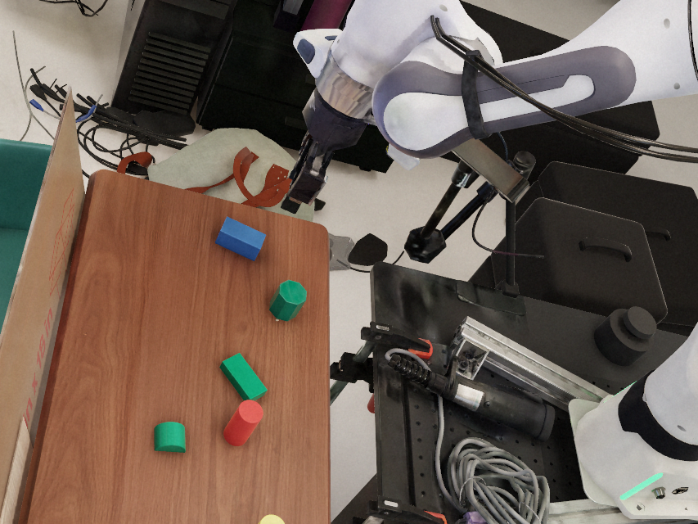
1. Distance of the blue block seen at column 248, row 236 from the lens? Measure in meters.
Its depth is about 1.34 m.
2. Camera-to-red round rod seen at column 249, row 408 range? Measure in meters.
Its depth is about 1.14 m.
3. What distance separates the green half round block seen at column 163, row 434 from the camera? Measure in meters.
I'd estimate 1.13 m.
